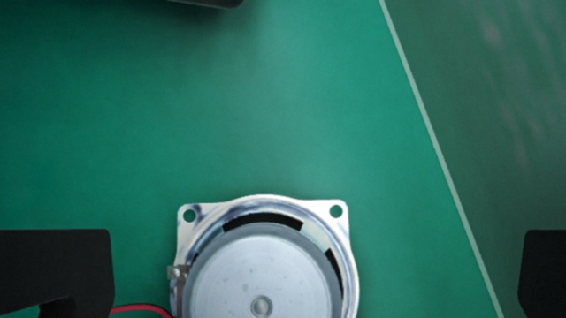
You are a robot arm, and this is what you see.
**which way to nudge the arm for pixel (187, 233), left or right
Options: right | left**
left

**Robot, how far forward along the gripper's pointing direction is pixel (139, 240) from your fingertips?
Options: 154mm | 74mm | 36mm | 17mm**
74mm

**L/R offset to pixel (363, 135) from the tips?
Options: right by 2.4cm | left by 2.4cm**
right by 2.4cm

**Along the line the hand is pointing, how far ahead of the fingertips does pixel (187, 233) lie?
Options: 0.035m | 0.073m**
0.073m

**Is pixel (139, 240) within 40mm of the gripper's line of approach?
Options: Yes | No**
No

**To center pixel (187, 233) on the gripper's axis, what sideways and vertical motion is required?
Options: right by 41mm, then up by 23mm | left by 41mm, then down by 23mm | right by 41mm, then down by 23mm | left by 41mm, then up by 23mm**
left by 41mm, then down by 23mm

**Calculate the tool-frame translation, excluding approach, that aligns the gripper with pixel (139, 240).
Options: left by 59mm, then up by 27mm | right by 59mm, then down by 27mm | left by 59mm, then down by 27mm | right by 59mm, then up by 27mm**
left by 59mm, then down by 27mm

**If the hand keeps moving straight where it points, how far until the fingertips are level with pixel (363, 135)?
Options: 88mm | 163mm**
88mm

